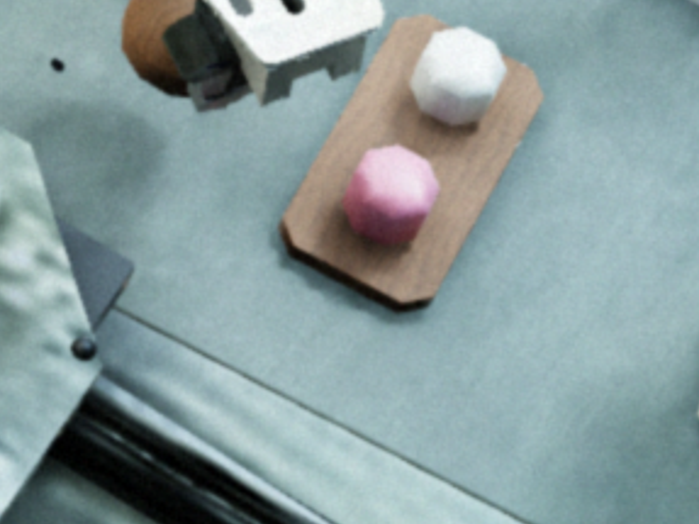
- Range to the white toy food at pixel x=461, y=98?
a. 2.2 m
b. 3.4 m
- a
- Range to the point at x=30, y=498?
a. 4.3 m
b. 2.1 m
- b
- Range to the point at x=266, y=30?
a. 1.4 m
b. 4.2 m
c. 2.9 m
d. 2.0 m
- d
